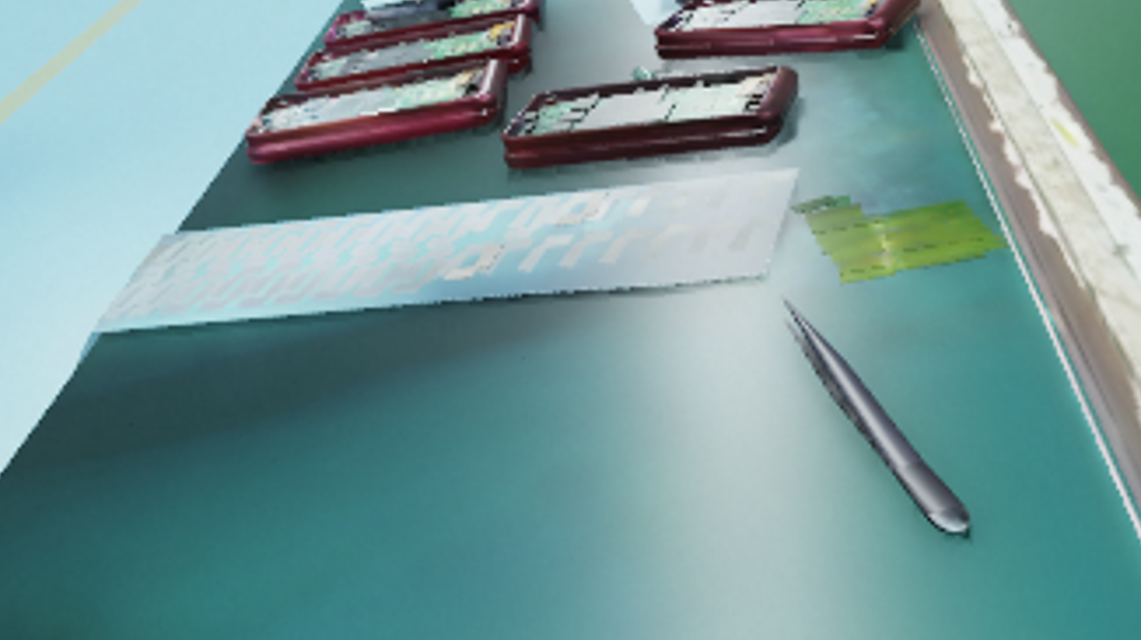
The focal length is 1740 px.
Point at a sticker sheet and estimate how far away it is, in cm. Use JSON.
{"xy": [278, 267], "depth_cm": 61.2}
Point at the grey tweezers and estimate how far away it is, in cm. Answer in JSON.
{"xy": [957, 519], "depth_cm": 38.5}
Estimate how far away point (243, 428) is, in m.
0.502
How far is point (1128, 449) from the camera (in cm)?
40.7
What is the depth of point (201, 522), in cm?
45.4
